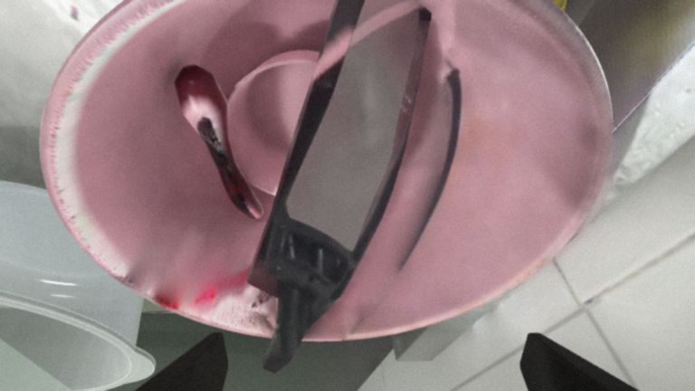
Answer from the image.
Relative to the camera, the red utensil at (x=192, y=84) sits at a depth of 18.0 cm.
Relative to the camera, the point at (x=179, y=90) sits at a depth of 18.2 cm.
Relative to the camera, the point at (x=258, y=272) sits at a depth of 22.8 cm.
Relative to the camera, the point at (x=542, y=3) sits at a depth of 10.1 cm.
Relative to the camera, the point at (x=508, y=33) sits at a depth of 13.9 cm.
Relative to the camera, the point at (x=209, y=66) sits at a depth of 22.7 cm.
The direct distance between the red utensil at (x=192, y=84) and the point at (x=209, y=66) works out to 5.6 cm.
Seen from the camera, the point at (x=216, y=281) lies at a depth of 25.3 cm.
